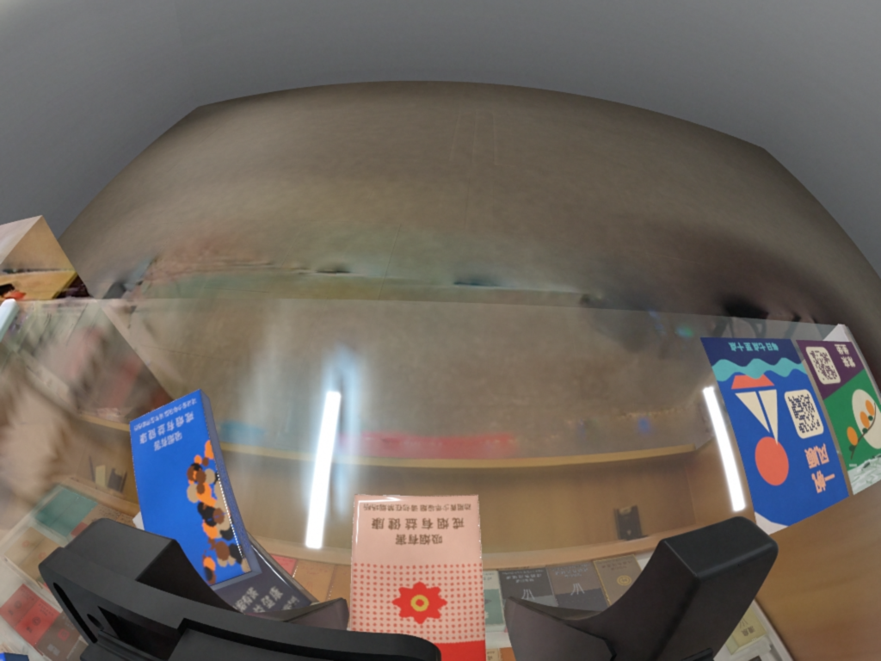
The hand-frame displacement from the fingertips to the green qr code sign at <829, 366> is 36.1 cm to the right, 6.4 cm up and 8.9 cm forward.
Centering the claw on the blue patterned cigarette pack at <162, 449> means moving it 13.4 cm to the left and 4.7 cm up.
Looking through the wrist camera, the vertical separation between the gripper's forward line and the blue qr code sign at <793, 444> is 2.5 cm up.
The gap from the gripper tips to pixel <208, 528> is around 10.0 cm.
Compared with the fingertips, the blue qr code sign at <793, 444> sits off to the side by 25.2 cm to the right.
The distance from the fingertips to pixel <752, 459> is 20.8 cm.
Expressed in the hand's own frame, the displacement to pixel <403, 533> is 0.9 cm to the left, 2.7 cm up and 1.9 cm forward.
